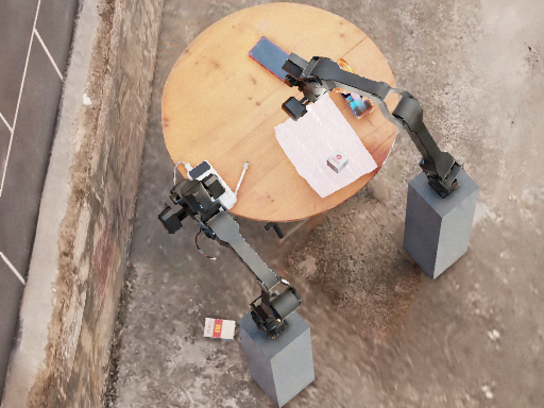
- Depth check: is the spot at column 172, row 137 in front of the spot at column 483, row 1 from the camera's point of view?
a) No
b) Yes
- b
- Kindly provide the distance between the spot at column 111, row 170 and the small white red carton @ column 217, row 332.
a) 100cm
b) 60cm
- b
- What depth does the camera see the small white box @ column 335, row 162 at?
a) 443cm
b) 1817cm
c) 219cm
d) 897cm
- a
